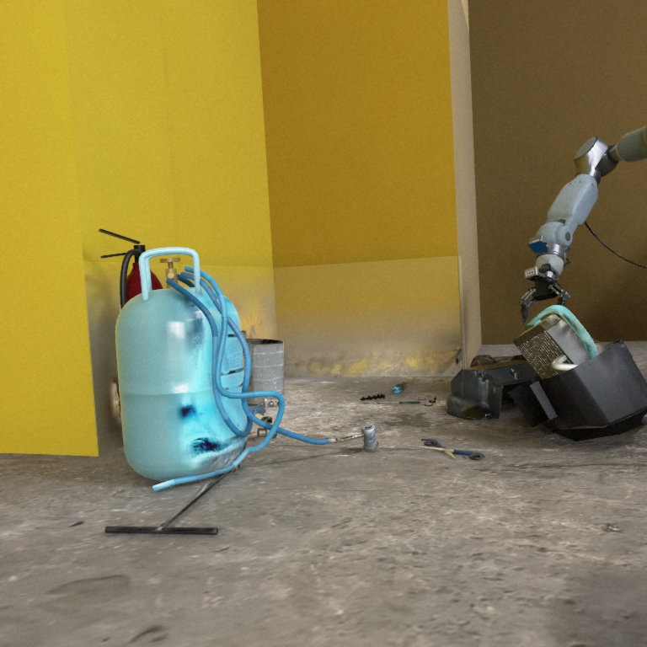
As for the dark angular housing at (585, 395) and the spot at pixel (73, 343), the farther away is the spot at pixel (73, 343).
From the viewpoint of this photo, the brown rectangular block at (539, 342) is one hundred thirty-five centimetres away.
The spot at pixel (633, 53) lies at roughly two hundred ninety-three centimetres from the camera.
